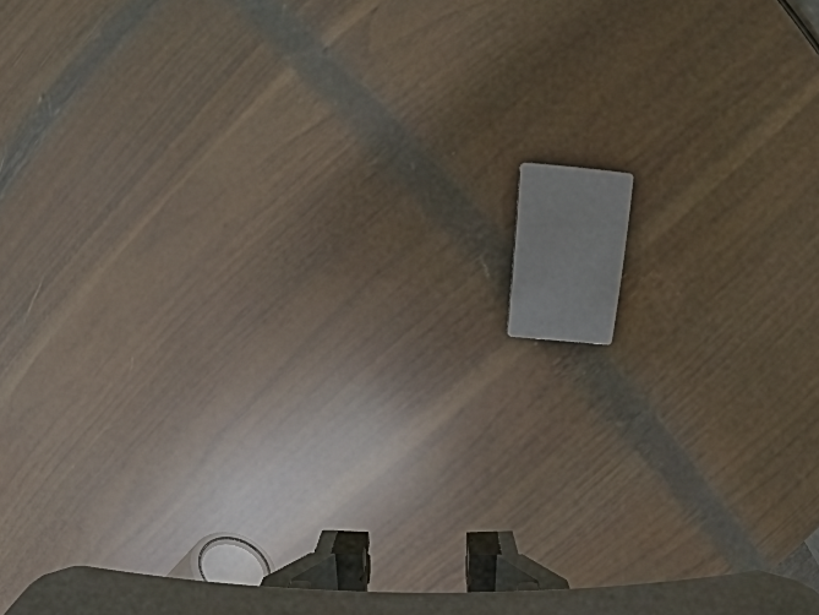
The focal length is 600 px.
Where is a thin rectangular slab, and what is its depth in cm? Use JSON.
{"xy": [583, 233], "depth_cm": 27.2}
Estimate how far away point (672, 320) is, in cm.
28.7
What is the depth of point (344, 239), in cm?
27.8
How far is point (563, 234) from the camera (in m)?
0.272
